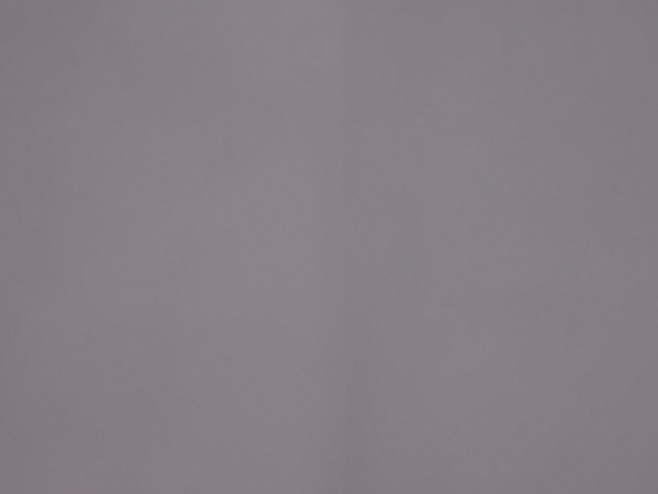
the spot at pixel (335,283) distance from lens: 136 mm.
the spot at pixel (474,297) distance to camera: 134 mm.
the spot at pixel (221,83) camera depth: 146 mm.
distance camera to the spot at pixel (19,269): 137 mm.
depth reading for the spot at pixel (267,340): 133 mm.
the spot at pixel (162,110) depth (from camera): 145 mm.
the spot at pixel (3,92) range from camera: 147 mm.
